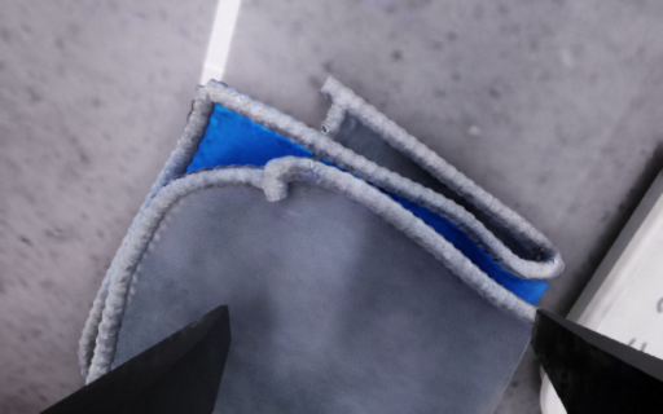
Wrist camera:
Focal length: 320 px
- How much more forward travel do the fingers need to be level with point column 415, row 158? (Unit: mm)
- 38mm
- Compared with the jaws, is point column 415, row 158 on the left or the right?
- right
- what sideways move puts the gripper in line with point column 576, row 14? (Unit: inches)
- 2.5in right
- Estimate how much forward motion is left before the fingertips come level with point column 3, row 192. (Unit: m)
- 0.033m
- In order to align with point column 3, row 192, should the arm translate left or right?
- left
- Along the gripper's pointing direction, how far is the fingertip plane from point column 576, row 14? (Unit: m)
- 0.047m
